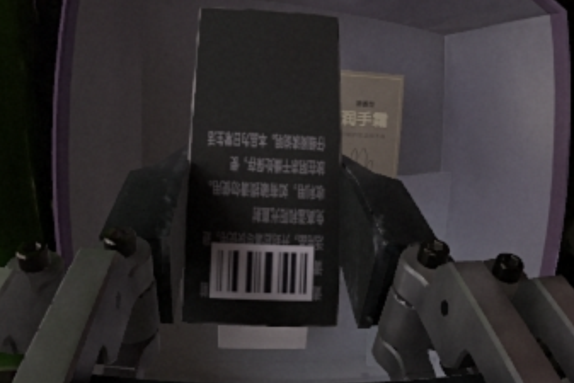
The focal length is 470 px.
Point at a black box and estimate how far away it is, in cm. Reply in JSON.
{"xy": [278, 133], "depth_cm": 11.1}
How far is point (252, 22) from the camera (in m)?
0.12
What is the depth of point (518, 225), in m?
0.24
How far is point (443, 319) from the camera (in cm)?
5.9
